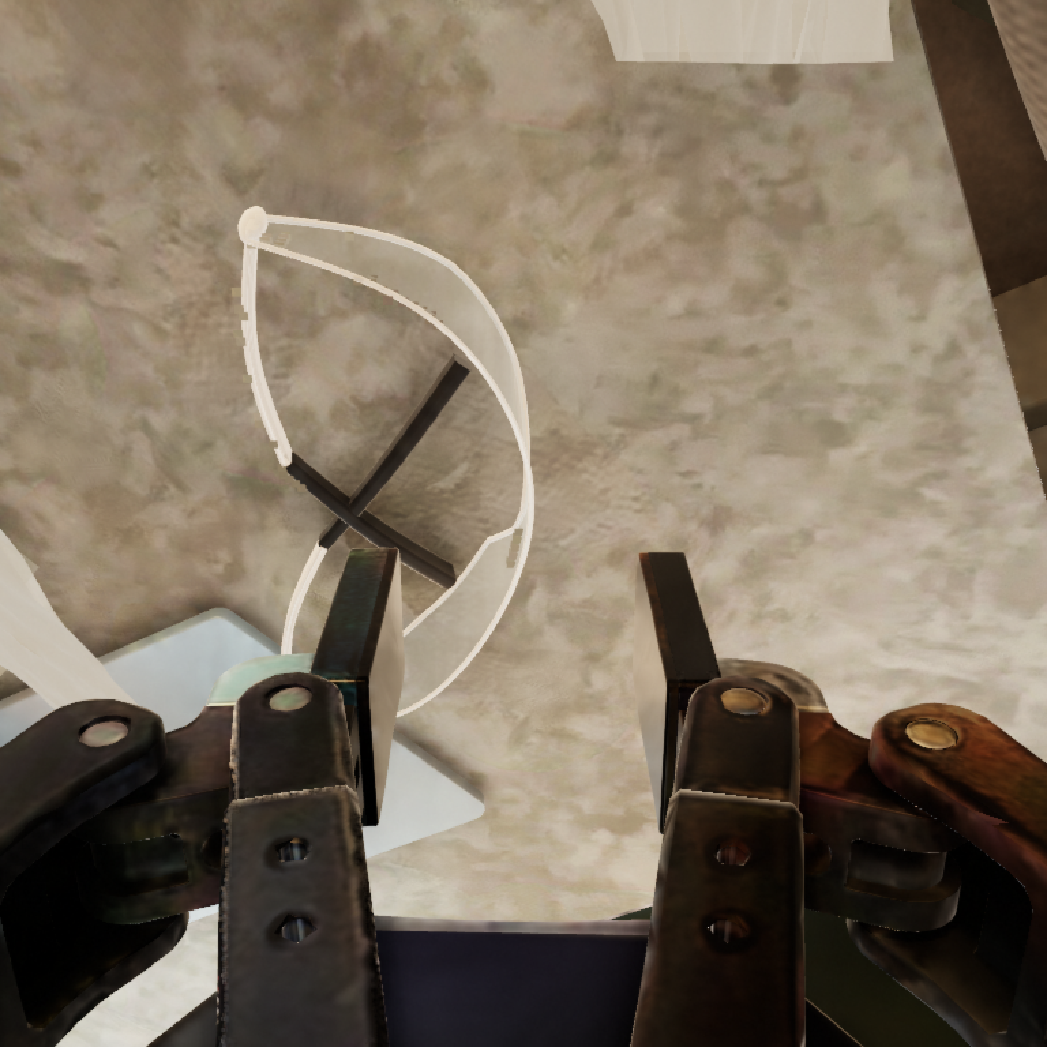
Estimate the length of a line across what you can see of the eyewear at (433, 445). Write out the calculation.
Physical size ≈ 6.0 cm
Opposite edges: (278, 468), (528, 431)
Size in the image = √((528 - 278)² + (468 - 431)²) = 253 px
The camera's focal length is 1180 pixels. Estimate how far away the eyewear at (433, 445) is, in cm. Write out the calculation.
Distance = focal length × physical size / size in the image = 1180 × 6.0 / 253 = 28.0 cm
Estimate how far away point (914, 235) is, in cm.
28.0
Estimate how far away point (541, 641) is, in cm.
34.9
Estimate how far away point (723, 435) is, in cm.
31.0
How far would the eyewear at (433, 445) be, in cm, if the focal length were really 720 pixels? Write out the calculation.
Distance = focal length × physical size / size in the image = 720 × 6.0 / 253 = 17.1 cm
